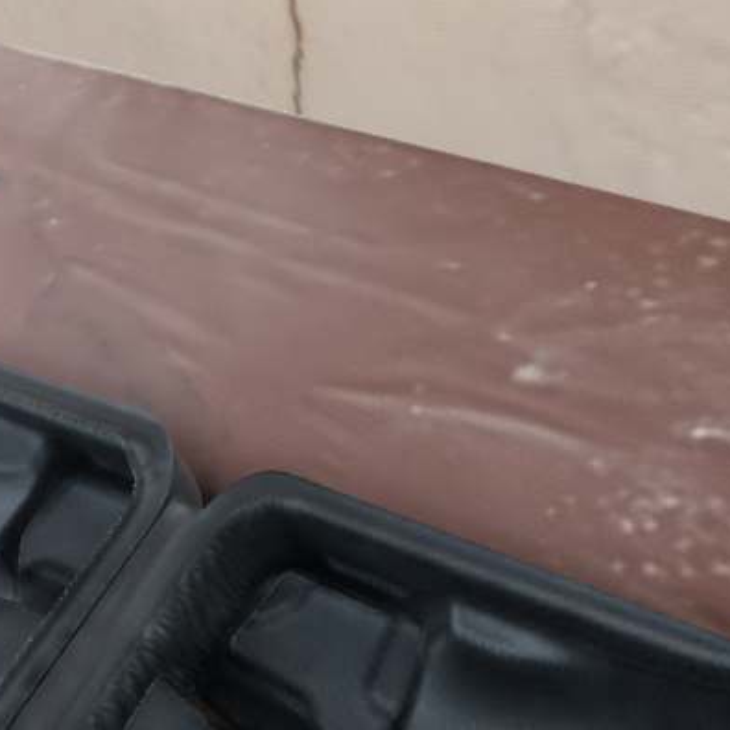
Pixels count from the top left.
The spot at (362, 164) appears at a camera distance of 30.9 centimeters.
